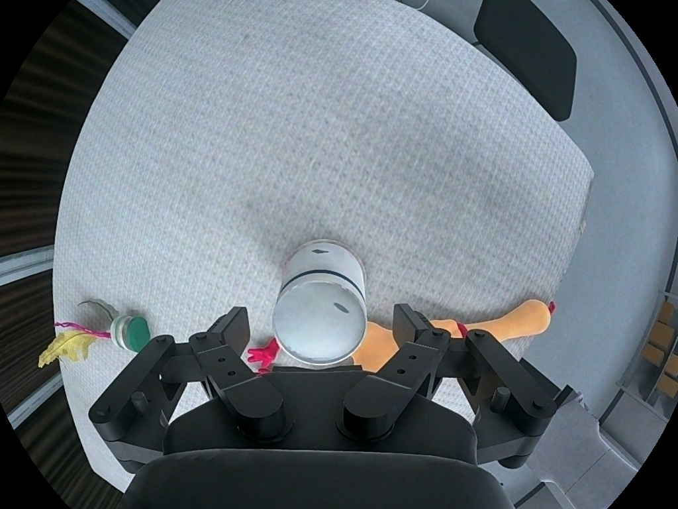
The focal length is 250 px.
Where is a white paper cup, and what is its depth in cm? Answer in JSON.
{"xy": [328, 283], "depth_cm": 13.2}
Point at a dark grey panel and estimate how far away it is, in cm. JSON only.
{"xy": [534, 44], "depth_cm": 39.3}
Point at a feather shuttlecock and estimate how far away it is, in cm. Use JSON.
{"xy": [126, 334], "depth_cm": 18.8}
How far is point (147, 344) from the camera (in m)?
0.082
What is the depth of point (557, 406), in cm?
27.2
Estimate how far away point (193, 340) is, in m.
0.091
